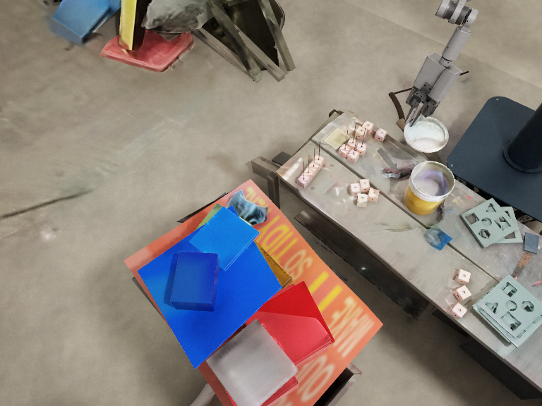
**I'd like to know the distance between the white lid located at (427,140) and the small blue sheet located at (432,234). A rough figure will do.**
0.3 metres

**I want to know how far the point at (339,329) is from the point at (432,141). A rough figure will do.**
0.6 metres

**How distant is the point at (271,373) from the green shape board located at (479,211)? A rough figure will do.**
0.8 metres

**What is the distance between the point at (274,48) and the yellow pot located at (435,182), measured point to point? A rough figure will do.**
1.5 metres

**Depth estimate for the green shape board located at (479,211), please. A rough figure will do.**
1.3 metres

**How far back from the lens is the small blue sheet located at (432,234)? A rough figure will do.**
1.3 metres

